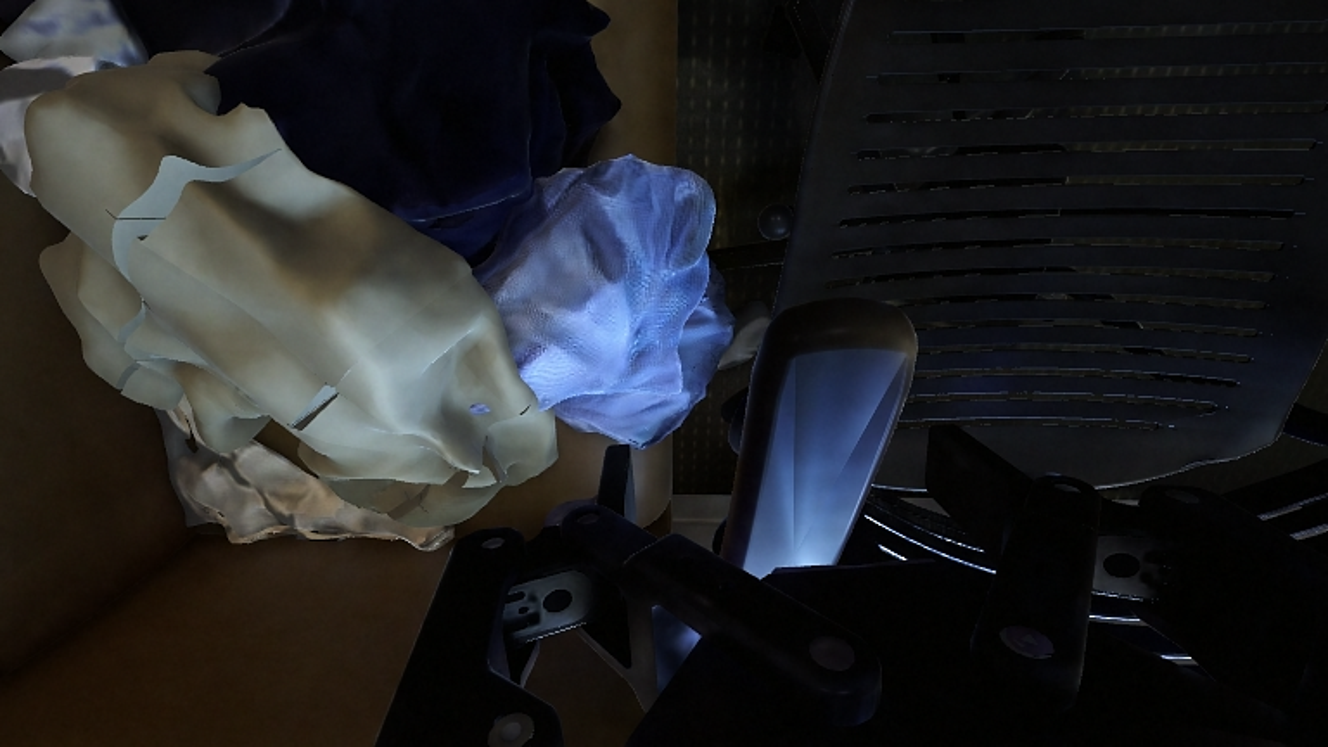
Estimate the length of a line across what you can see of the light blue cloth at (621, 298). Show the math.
Actual size ≈ 16.3 cm
Endpoints: (510, 351), (708, 257)
Apparent size = √((708 − 510)² + (351 − 257)²) = 219 px
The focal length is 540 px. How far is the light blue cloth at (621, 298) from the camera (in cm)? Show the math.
Depth = focal length × actual size / apparent size = 540 × 16.3 / 219 = 40.2 cm
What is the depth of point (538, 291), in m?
0.400
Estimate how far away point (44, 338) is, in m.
0.431
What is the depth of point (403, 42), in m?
0.291
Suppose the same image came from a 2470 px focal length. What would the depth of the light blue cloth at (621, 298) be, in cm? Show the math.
Depth = focal length × actual size / apparent size = 2470 × 16.3 / 219 = 183.8 cm
